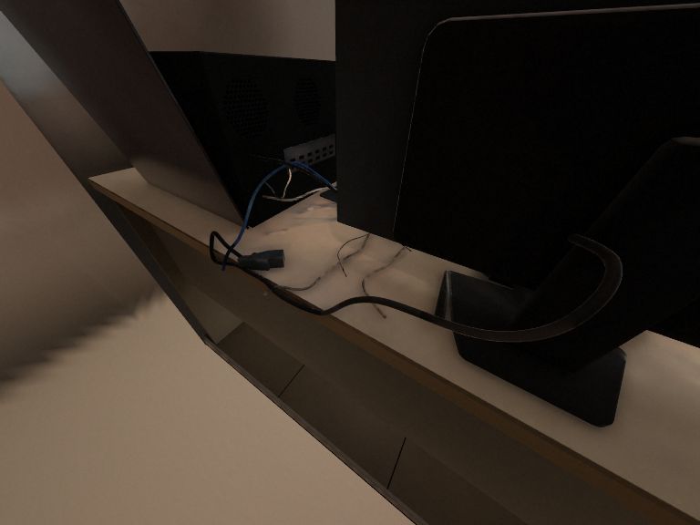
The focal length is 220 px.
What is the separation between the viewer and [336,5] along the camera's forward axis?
18.4 centimetres

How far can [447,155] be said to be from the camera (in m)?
0.176

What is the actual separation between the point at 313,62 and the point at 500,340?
470 millimetres

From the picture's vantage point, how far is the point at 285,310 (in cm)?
45.1

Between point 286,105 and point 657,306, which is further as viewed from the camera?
point 286,105

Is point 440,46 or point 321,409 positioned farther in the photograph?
point 321,409

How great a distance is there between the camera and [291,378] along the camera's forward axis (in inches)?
36.32

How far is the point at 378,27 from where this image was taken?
0.582ft

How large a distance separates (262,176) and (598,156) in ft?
1.247

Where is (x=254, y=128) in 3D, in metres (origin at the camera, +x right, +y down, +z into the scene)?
(-0.139, -0.194, 0.325)

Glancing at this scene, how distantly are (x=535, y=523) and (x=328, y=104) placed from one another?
823 millimetres

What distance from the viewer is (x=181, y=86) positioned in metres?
0.285

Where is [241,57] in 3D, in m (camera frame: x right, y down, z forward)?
(-0.134, -0.254, 0.278)

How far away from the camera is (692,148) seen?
103 millimetres

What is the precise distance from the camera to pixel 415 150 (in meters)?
0.186

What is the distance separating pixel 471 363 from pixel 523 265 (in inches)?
4.00

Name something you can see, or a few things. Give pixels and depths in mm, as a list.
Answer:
- power cord (579, 314): 105 mm
- computer case panel (139, 112): 302 mm

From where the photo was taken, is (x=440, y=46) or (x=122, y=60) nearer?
(x=440, y=46)
